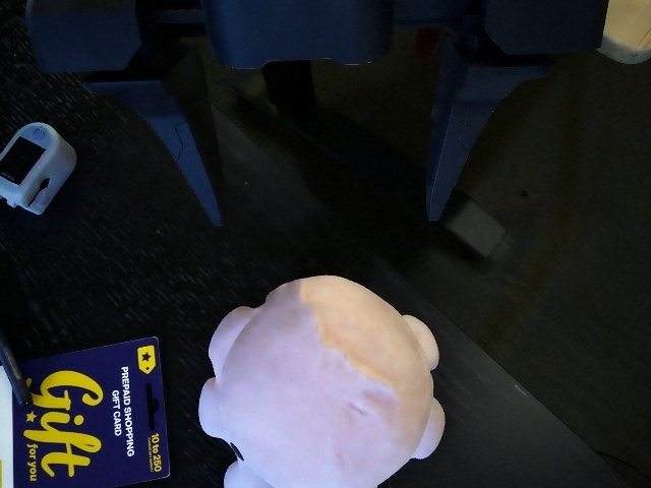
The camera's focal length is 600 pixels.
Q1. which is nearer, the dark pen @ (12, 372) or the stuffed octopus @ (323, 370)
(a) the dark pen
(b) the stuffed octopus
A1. b

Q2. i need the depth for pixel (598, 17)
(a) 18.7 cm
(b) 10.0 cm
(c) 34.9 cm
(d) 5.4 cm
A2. a

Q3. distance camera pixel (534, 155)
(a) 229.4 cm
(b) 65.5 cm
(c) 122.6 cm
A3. c

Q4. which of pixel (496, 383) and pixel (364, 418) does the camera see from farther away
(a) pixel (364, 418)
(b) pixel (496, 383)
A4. b

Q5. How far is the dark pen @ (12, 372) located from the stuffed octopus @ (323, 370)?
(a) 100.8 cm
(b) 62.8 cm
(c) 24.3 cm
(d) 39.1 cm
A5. c

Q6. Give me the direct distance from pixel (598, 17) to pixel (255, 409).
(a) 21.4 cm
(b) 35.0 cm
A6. a

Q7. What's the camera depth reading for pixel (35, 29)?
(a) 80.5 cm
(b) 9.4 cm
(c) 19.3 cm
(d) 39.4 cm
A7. c

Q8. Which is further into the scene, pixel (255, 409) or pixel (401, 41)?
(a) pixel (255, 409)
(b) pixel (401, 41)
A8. b

